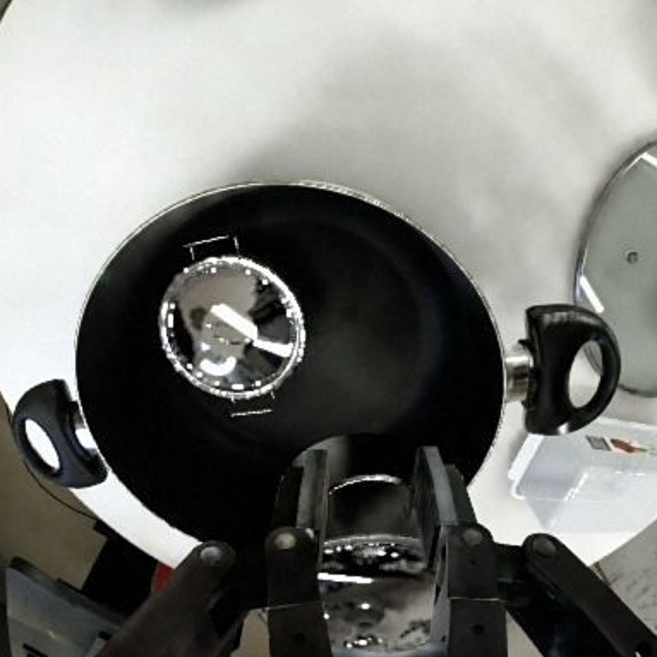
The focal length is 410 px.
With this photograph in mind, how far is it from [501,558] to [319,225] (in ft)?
0.75

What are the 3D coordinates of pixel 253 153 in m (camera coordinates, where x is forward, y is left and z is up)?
(0.261, 0.051, 0.119)

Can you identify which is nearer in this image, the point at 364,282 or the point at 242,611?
the point at 242,611

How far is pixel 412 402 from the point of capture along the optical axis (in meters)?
0.32

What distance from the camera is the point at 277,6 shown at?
0.724 feet

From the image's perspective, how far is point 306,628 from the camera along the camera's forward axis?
6.7 centimetres

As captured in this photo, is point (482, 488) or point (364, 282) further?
point (482, 488)

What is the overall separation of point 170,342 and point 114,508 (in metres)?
0.27

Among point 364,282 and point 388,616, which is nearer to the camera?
point 388,616

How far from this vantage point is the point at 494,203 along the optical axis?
266 mm

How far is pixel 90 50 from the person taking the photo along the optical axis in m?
0.23

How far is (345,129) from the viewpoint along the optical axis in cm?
25.3

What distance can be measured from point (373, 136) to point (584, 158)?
158 mm

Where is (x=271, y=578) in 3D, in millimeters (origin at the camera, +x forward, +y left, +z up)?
(83, 14, -57)

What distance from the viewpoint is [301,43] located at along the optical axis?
23.2 cm

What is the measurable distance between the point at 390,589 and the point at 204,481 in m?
0.21

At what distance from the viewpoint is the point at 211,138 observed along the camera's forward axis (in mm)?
257
